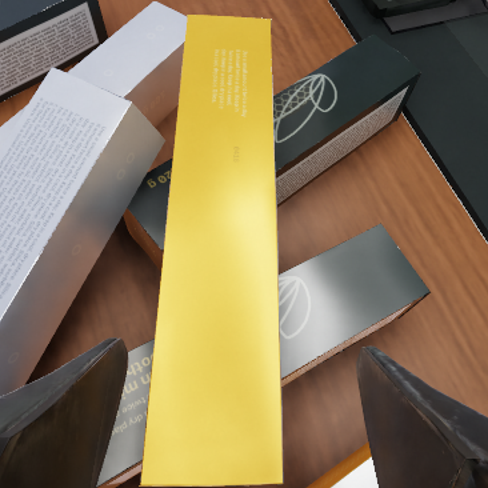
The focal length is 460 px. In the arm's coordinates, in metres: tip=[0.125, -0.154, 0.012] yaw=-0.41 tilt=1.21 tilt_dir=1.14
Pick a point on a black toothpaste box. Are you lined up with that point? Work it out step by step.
Black toothpaste box: pixel (323, 319)
Spot straight below the gripper: (233, 364)
Offset right in the picture ≈ 0.036 m
Offset up in the picture ≈ 0.019 m
Picture right, in the arm's axes = (cos(yaw), sin(yaw)) = (cos(-0.41), sin(-0.41)) = (0.917, -0.399)
Picture up, in the arm's axes = (-sin(yaw), cos(yaw)) = (0.399, 0.917)
Move = offset right × picture right + offset up × picture up = 0.036 × (0.917, -0.399) + 0.019 × (0.399, 0.917) = (0.041, 0.003) m
Target = tip + move = (0.125, -0.154) + (0.041, 0.003) = (0.166, -0.151) m
Length of the move = √(0.041² + 0.003²) = 0.041 m
Lined up (within 0.02 m)? 0.041 ≥ 0.02, so no
